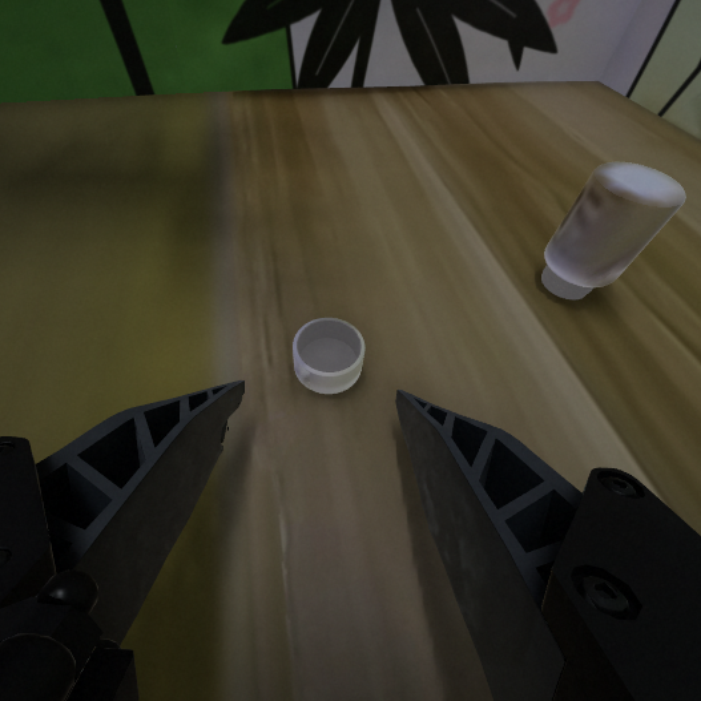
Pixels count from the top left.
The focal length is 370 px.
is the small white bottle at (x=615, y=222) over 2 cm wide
yep
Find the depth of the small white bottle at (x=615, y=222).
14.1 cm
